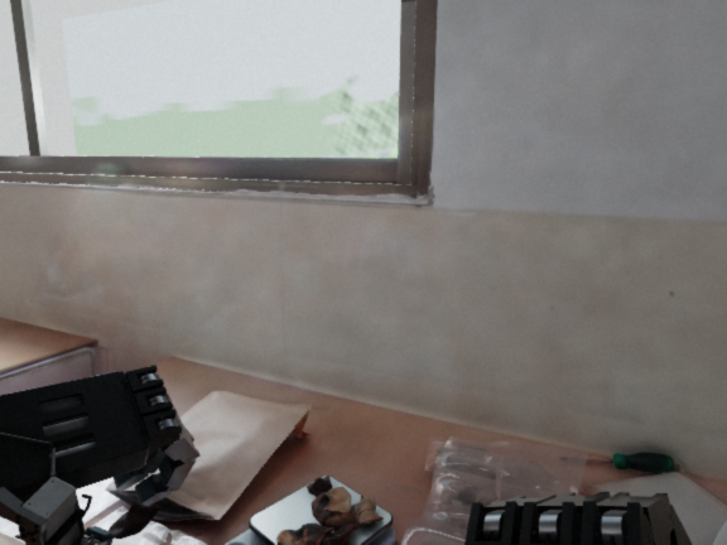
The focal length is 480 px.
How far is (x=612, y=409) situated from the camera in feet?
2.362

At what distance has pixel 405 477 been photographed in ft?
2.259

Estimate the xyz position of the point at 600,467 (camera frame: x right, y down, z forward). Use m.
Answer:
(0.356, 0.292, 0.702)

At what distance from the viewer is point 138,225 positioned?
114.3 cm

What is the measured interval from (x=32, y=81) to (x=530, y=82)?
1223 mm

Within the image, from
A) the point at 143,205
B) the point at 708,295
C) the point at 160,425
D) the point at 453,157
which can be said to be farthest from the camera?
the point at 143,205

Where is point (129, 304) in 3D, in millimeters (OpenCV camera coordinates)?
(-561, 78, 1208)

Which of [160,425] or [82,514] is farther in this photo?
[160,425]

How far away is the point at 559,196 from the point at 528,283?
0.142 meters

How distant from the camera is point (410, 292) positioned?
847 millimetres

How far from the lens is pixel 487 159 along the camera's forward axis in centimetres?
74.6

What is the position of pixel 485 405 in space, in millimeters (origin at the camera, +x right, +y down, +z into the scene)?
(211, 229, 818)

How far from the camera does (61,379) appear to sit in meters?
1.182

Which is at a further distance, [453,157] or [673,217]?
[453,157]

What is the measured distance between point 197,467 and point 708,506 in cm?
66.9

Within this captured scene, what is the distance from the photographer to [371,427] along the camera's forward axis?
82.7 centimetres

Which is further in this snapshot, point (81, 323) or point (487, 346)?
point (81, 323)

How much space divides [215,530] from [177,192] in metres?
0.709

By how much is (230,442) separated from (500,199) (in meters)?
0.538

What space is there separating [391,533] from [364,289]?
0.427 m

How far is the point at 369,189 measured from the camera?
2.808 feet

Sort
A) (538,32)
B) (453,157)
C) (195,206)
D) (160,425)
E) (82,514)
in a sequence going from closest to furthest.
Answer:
(82,514) < (160,425) < (538,32) < (453,157) < (195,206)

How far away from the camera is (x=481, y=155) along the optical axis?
750mm
